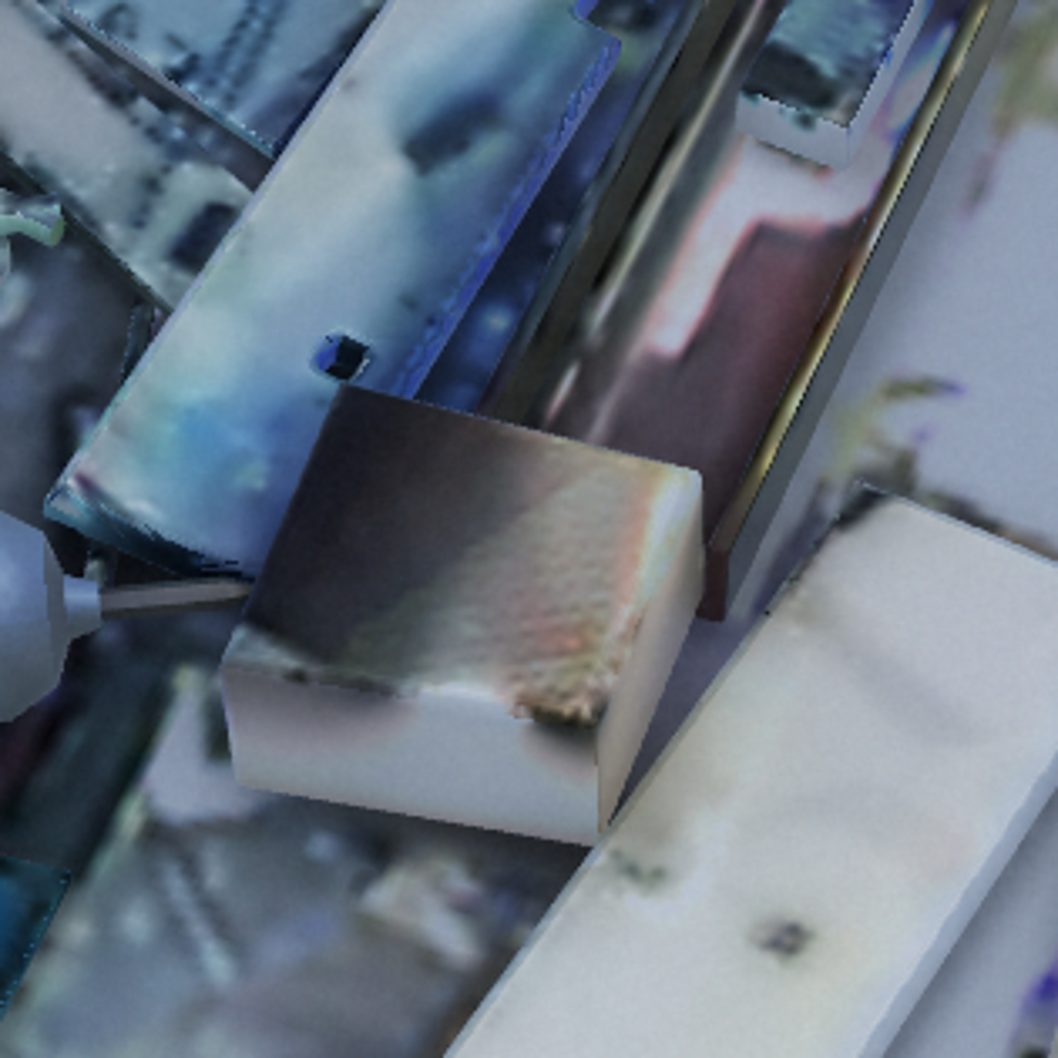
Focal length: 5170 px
**Question:** Edge to edge, how wide is the small block? Give it in millimeters.
**Answer:** 78

